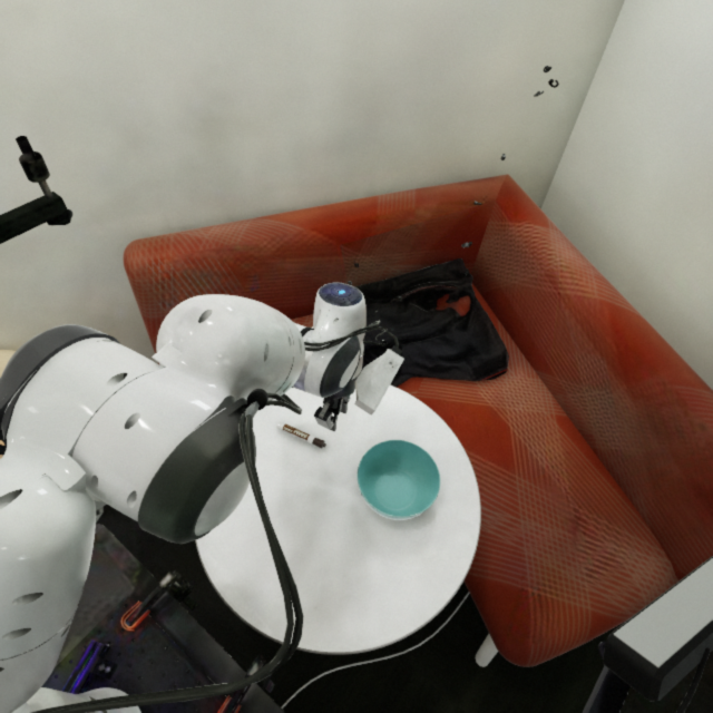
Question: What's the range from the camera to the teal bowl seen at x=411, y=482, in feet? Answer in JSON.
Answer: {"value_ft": 3.6}

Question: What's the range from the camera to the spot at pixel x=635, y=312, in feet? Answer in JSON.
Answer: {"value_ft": 4.5}

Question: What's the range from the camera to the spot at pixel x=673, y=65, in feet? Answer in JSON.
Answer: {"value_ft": 4.3}

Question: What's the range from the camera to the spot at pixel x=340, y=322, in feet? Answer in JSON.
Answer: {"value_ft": 2.5}

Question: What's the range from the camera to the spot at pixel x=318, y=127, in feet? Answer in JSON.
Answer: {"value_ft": 4.6}

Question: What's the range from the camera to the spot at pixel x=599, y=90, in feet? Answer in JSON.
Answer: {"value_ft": 5.2}

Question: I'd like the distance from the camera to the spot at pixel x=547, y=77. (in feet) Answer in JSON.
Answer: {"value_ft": 5.0}

